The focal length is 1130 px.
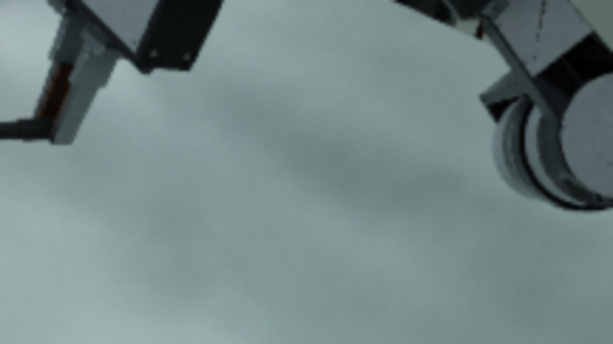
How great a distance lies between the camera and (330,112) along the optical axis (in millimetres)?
1029

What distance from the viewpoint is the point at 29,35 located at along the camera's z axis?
1039 mm

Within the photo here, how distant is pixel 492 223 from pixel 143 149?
297 millimetres

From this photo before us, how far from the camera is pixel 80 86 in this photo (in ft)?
2.321

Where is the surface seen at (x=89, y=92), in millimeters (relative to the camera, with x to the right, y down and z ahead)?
(-139, -51, 716)

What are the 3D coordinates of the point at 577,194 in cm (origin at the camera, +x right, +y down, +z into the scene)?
(16.2, 1.4, 69.3)

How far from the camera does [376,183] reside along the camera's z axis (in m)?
0.959

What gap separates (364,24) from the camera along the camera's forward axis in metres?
1.160

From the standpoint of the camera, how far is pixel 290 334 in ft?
2.642

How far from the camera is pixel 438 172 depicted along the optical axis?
988 millimetres

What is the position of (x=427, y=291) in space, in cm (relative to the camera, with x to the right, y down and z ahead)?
(9.2, 9.1, 86.7)

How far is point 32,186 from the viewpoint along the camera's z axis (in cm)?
87.7

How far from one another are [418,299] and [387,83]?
0.287m

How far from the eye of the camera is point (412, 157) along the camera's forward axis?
3.272 feet
